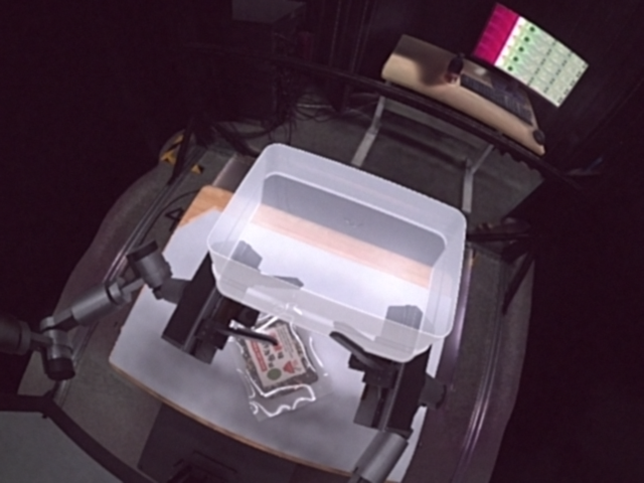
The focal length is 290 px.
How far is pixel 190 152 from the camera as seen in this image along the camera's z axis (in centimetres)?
167.2

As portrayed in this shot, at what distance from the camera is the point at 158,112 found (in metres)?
1.506

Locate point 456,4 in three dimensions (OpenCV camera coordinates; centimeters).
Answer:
(82.8, -146.1, 121.3)

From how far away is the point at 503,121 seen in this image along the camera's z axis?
1029 mm

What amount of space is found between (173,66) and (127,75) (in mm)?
291

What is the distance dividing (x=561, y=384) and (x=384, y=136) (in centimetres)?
189.4

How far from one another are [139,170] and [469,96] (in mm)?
1891

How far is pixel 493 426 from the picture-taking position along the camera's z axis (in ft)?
3.657

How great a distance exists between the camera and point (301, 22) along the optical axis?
1.423 m

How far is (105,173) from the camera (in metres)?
1.309

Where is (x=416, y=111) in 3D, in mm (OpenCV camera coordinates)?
(595, -824, 1628)

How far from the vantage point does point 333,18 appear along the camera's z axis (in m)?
1.492

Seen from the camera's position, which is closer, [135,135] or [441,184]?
[135,135]

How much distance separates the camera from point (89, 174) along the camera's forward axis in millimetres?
1195

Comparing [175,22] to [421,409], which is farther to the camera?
[175,22]

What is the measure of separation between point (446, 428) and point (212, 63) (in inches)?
92.11

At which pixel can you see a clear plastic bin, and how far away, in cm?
(376, 251), 22.8 cm

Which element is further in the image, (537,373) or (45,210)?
(537,373)
